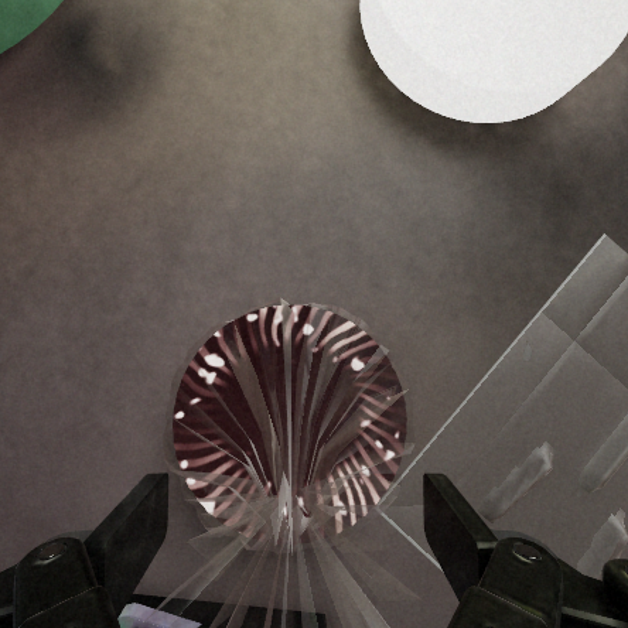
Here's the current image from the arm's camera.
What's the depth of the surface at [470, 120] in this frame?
That's 28.7 cm.
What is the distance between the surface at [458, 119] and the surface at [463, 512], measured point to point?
Straight line: 30.8 cm.
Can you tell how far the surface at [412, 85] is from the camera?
About 27.2 cm.
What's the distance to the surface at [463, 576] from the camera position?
The surface at [463, 576] sits about 9.1 cm away.
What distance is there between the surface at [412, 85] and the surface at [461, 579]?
Somewhere around 32.0 cm.
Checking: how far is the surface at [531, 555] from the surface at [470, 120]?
About 32.0 cm.
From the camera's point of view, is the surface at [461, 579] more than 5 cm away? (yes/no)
yes
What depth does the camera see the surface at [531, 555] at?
7.4 cm, roughly.
